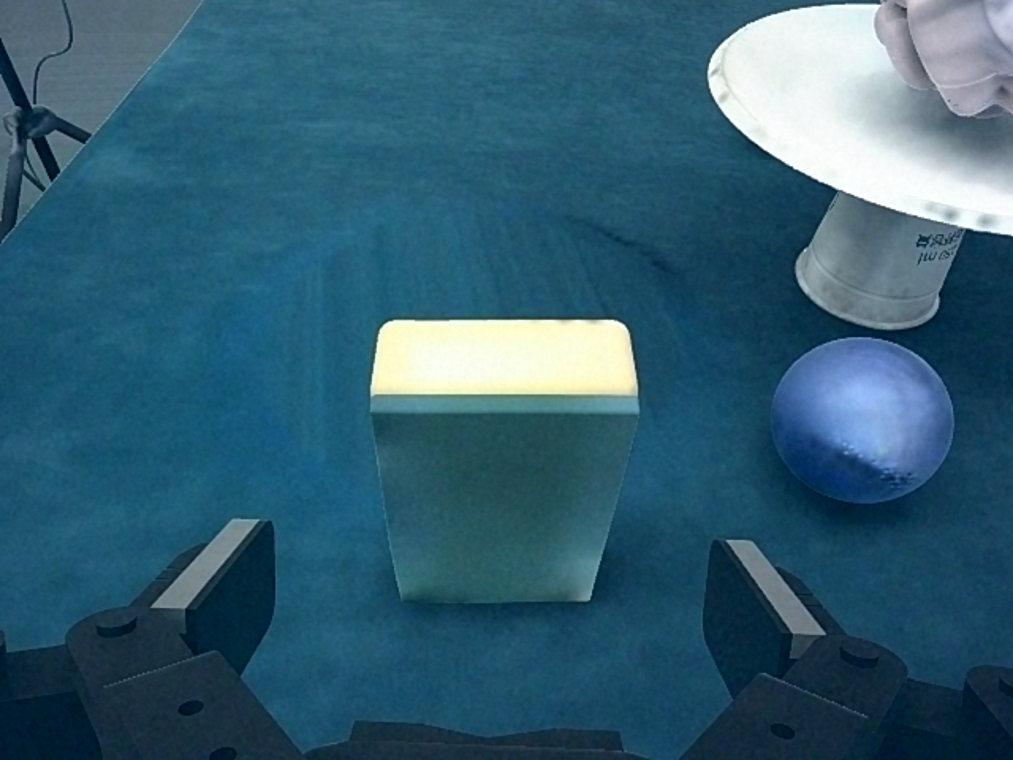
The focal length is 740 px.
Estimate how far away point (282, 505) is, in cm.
28.6
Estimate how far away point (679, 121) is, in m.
0.515
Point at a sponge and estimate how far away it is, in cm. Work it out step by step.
Position in the image: (450, 418)
Opposite edges: (376, 461), (626, 461)
Size in pixels = 626 - 376 = 250 px
Actual size ≈ 6.6 cm
Depth = focal length * actual size / size in pixels = 740 * 6.6 / 250 = 19.5 cm
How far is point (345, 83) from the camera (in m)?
0.542
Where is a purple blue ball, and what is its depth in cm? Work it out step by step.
Position in the image: (869, 404)
Opposite edges: (862, 337), (862, 503)
Size in pixels = 503 - 337 = 166 px
Actual size ≈ 6.0 cm
Depth = focal length * actual size / size in pixels = 740 * 6.0 / 166 = 26.7 cm
